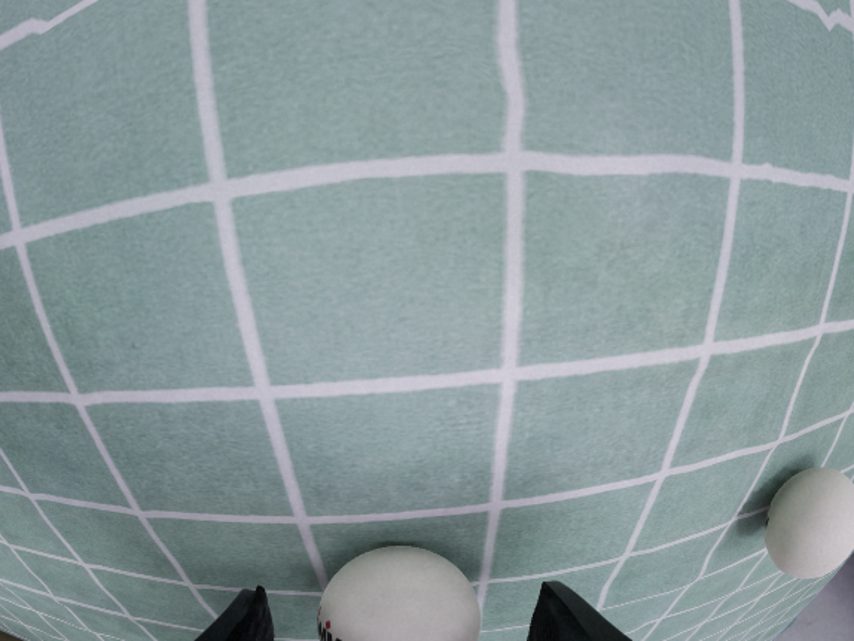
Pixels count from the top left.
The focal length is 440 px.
How far apart sideways are the gripper tips and the spot at (387, 426), and in what direction? Answer in a sentence.
=> I'd say 3mm to the left.
Distance and direction, both horizontal and vertical, from the gripper's aim to the spot at (595, 503)? Answer in a sentence.
=> Move the gripper 53mm to the right and 22mm up.
How far is the spot at (595, 503) beyond where the jaws currently end, along the gripper axis? Tell me briefly.
=> Approximately 17mm.
Project the fingertip-to-spot at (387, 426) vector onto the approach axis: how long is it? Tell me briefly.
=> Approximately 8mm.
